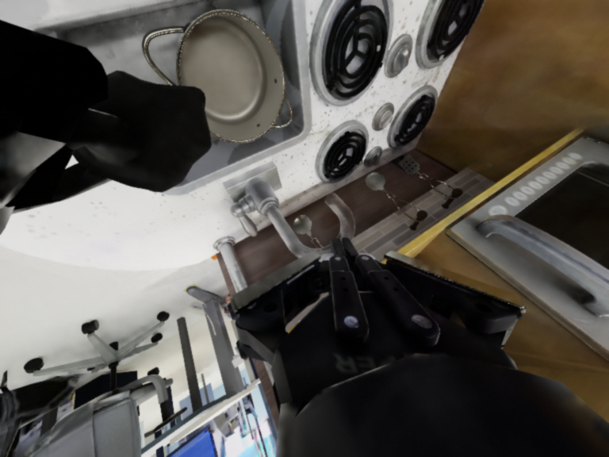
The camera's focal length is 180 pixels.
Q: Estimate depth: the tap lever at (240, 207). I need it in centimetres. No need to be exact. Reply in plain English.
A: Close to 29 centimeters.
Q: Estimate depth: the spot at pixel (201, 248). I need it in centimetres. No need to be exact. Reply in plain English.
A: Close to 38 centimeters.
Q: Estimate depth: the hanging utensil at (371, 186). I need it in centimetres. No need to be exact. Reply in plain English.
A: Close to 40 centimeters.
